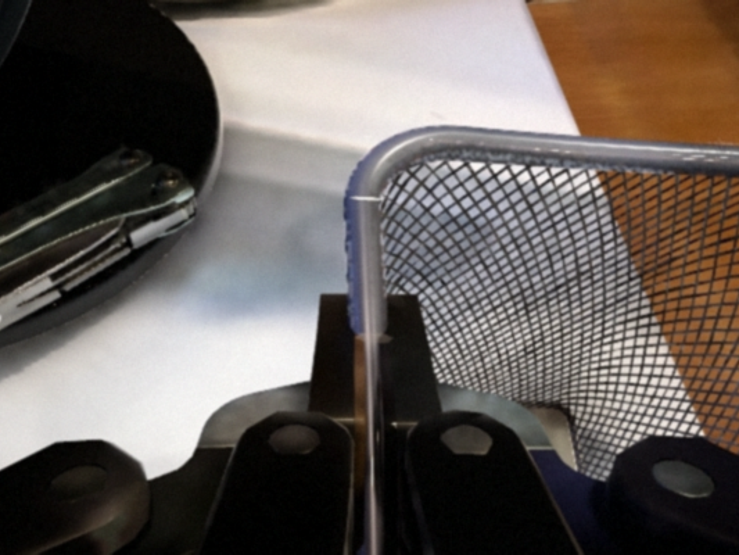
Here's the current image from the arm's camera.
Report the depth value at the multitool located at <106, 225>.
Roughly 193 mm.
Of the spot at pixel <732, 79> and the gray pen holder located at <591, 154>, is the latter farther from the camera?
No.
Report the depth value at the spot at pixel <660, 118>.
Looks like 1385 mm.
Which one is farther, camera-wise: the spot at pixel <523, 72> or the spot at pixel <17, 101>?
It's the spot at pixel <523, 72>.
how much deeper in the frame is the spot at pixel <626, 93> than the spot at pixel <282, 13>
That's about 1105 mm.
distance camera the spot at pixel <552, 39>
1472 mm or so.
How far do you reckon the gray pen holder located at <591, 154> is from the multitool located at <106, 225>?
Looks like 140 mm.
